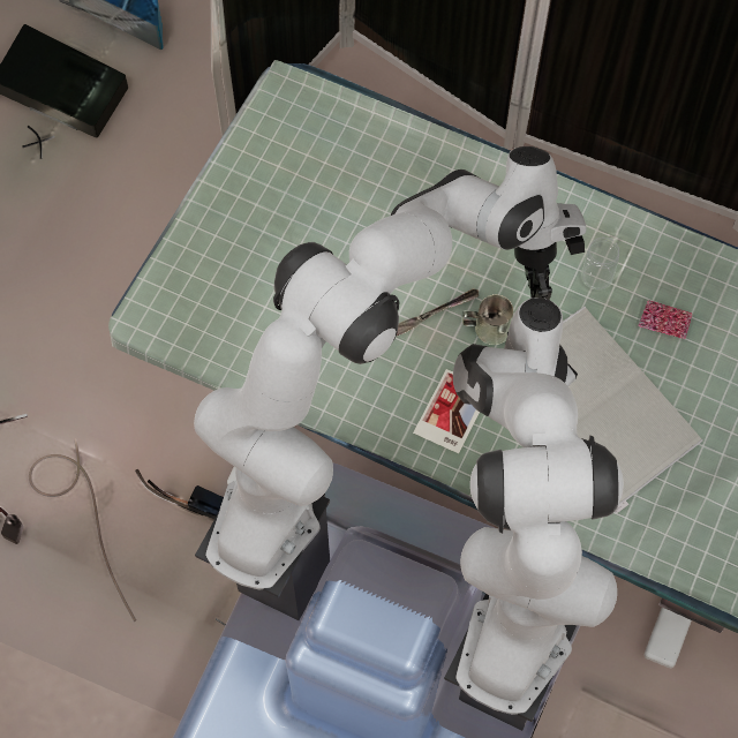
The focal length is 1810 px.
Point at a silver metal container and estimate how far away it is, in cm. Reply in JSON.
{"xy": [502, 314], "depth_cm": 346.0}
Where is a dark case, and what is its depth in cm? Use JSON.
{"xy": [31, 80], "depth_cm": 444.3}
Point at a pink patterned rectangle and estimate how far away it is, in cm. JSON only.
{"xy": [663, 324], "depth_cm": 345.2}
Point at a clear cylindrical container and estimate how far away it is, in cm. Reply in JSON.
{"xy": [593, 268], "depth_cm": 340.4}
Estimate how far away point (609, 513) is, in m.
2.609
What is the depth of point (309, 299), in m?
2.766
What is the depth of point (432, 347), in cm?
343.7
